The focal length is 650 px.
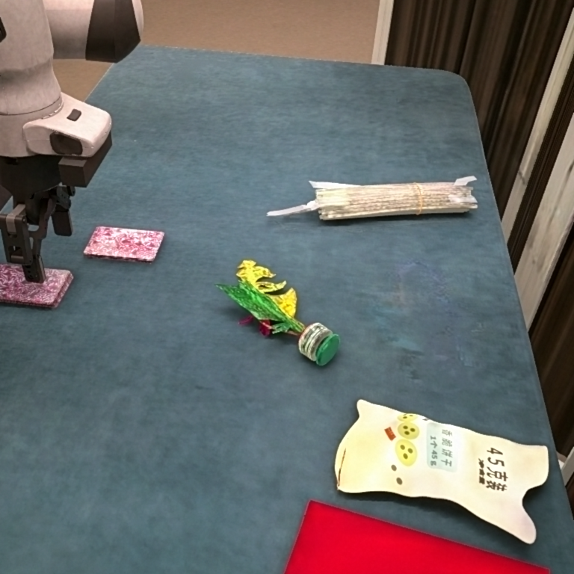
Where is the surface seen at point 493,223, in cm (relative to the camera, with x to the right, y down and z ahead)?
(29.4, -9.0, 92.7)

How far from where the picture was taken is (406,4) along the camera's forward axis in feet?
4.988

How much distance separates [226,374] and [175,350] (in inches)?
2.67

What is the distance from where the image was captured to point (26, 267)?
2.399 feet

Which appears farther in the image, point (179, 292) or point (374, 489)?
point (179, 292)

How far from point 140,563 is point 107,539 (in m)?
0.037

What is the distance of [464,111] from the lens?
3.891ft

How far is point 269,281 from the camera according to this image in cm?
81.7

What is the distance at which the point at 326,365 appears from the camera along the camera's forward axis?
0.716m

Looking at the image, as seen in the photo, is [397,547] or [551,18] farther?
[551,18]

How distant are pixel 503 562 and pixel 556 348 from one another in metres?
0.628

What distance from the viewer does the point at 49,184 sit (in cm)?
69.3

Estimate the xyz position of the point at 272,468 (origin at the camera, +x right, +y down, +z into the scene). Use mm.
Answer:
(-14, 171, 617)

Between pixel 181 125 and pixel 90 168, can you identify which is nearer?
pixel 90 168

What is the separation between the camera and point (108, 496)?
1.931 feet

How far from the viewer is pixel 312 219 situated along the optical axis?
3.015 ft

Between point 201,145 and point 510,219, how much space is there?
81.5 centimetres

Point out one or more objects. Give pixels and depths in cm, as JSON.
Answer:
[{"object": "cream snack bag", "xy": [426, 463], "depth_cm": 58.3}]
